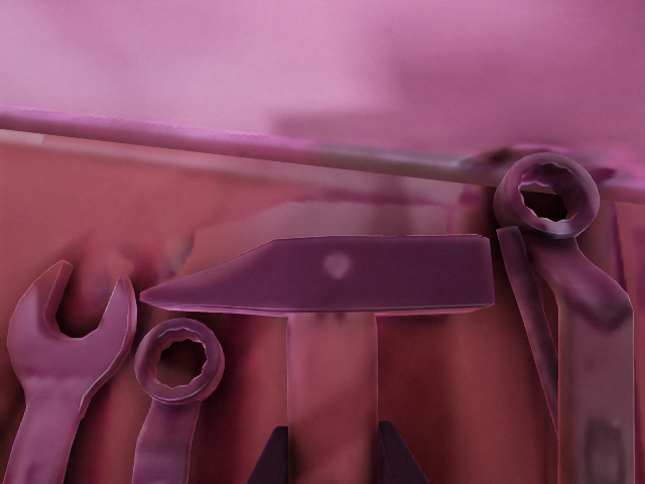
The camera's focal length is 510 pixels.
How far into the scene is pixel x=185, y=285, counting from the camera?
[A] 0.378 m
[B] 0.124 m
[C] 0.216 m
B
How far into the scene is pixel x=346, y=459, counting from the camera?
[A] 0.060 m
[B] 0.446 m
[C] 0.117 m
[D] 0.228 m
C
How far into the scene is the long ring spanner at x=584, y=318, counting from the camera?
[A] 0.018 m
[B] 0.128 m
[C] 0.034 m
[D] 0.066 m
B
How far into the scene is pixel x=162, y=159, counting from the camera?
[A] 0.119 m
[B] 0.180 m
B
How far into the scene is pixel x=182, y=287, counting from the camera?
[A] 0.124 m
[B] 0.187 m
A
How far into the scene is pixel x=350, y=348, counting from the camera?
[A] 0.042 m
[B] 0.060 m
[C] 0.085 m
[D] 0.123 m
D
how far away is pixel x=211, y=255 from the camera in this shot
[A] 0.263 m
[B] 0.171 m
B
